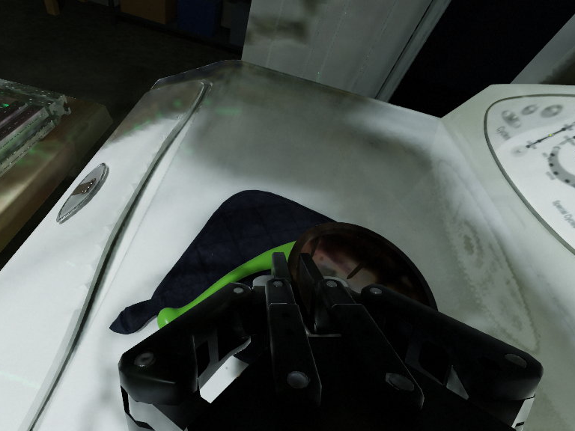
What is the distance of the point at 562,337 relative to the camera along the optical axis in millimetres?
297

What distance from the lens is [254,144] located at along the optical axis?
13.59 inches

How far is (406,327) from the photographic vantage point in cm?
12.4

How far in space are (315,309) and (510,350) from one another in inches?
2.77

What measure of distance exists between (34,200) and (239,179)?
26.5 cm

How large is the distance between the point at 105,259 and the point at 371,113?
1.519ft

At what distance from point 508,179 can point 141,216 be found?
480 mm

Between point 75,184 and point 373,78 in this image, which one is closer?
point 75,184

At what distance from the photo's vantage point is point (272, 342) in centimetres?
8.5

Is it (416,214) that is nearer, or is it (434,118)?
(416,214)

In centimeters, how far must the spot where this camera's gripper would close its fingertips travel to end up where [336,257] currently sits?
5.0

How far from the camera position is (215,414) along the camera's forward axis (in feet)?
0.22

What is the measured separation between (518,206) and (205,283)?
41.4 cm

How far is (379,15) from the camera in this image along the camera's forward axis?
136.2cm

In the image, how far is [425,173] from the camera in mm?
423

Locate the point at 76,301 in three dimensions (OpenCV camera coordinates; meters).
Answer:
(-0.161, 0.065, 0.192)

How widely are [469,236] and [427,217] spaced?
53 millimetres

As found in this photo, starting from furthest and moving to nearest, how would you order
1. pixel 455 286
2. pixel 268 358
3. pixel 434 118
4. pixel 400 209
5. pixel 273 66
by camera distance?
pixel 273 66 > pixel 434 118 > pixel 400 209 > pixel 455 286 > pixel 268 358

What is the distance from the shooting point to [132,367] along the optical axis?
74 millimetres

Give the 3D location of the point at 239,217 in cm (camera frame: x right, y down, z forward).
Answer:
(-4.6, 0.2, 25.4)

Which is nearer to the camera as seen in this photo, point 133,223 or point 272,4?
point 133,223

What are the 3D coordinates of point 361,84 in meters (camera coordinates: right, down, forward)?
(0.393, -0.724, 1.597)

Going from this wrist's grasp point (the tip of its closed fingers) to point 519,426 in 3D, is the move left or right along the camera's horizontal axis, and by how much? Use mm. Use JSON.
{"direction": "right", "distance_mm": 69}

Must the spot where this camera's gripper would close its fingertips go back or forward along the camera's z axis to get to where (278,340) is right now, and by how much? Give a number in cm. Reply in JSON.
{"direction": "back", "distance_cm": 9.0}

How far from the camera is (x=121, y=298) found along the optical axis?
185 mm

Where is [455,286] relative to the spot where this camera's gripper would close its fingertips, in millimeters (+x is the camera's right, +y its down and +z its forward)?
(162, 39, 122)

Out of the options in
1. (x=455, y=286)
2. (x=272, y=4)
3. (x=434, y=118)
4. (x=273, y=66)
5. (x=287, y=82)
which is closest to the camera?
(x=455, y=286)
